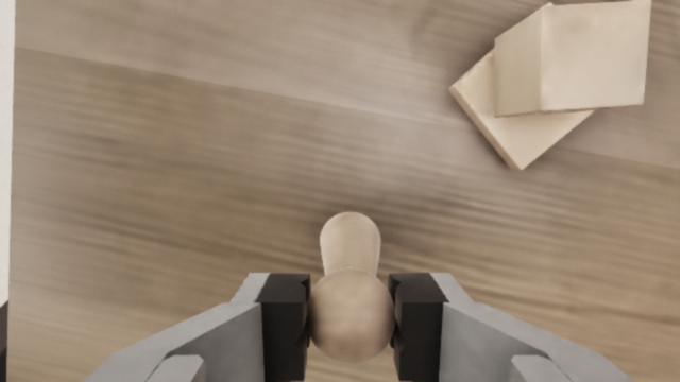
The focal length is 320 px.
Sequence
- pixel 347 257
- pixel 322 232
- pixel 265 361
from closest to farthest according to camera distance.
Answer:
pixel 265 361 < pixel 347 257 < pixel 322 232

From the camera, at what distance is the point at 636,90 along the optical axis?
94 millimetres

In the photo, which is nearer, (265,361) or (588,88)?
(265,361)

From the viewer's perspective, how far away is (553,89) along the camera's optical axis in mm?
94

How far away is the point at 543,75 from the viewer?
9.3 cm

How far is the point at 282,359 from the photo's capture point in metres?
0.065

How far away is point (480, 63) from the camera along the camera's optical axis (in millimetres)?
122

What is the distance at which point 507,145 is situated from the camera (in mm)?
127

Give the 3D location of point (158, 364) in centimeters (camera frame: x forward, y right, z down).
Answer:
(4.3, -2.5, 2.4)

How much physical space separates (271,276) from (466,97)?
100 mm

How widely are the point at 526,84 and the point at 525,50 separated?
1.1 centimetres

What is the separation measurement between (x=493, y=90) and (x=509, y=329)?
99mm

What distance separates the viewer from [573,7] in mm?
90

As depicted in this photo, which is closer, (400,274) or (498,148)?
(400,274)

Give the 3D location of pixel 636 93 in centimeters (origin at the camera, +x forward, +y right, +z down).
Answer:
(9.4, 8.8, -2.9)

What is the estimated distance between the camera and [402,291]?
0.067 m

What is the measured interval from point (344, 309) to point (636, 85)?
10.7 centimetres

